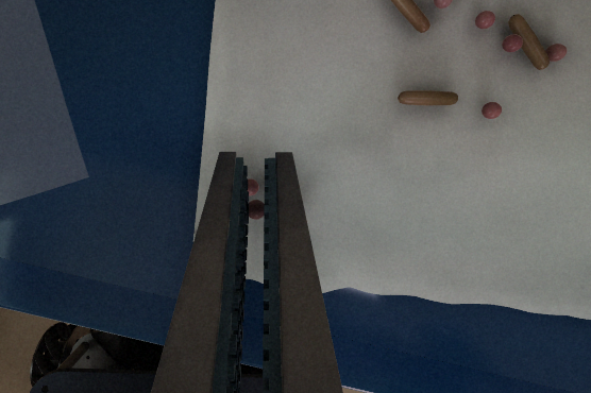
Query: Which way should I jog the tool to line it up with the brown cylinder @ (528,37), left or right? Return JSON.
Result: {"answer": "right"}
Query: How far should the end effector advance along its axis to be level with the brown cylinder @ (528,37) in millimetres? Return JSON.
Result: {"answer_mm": 52}
